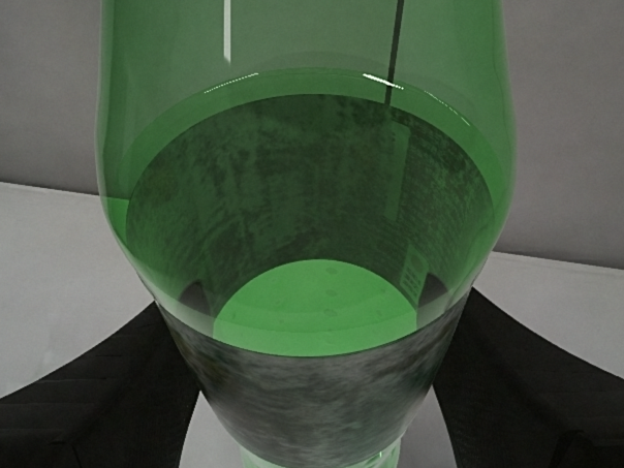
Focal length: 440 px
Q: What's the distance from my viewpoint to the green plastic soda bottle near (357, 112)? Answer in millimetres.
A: 39 mm.
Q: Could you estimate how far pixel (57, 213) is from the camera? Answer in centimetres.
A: 33 cm.
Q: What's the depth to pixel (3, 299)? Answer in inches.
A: 11 in.
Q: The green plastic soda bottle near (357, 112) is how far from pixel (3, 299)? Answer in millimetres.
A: 311 mm.
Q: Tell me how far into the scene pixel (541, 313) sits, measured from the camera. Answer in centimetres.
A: 26 cm.
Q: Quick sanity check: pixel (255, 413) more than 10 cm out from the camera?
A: No.
